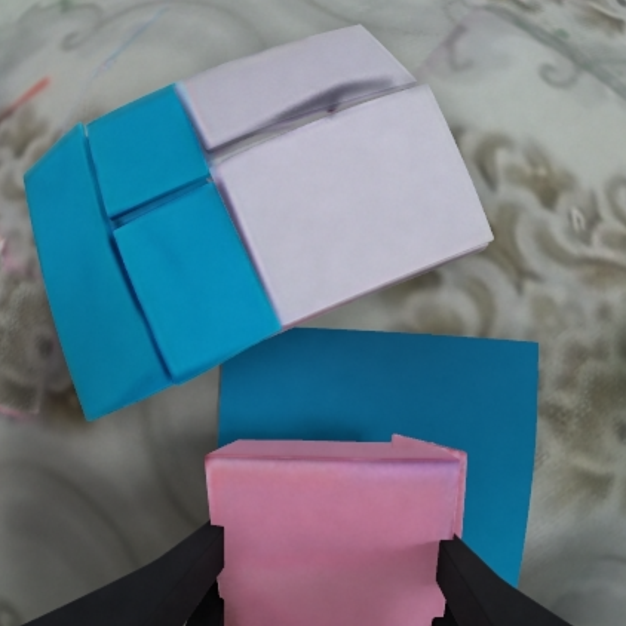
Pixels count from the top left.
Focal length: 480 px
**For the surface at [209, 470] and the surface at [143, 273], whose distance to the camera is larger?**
Of the surface at [209, 470] and the surface at [143, 273], the more distant from the viewpoint is the surface at [143, 273].

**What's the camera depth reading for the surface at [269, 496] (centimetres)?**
Relative to the camera, the surface at [269, 496] sits at a depth of 9.3 centimeters.

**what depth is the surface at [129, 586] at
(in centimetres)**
The distance between the lens and the surface at [129, 586] is 6.3 centimeters.

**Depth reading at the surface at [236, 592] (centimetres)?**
The range from the camera to the surface at [236, 592] is 9.0 centimeters.

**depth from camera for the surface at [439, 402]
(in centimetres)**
The surface at [439, 402] is at a depth of 14.9 centimeters.

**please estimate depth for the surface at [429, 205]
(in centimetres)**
The camera sees the surface at [429, 205] at a depth of 15.0 centimeters.

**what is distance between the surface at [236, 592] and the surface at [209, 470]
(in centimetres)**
The Euclidean distance from the surface at [236, 592] to the surface at [209, 470] measures 2.8 centimeters.

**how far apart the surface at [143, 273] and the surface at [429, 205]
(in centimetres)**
Going straight from the surface at [143, 273] to the surface at [429, 205] covers 9.3 centimeters.

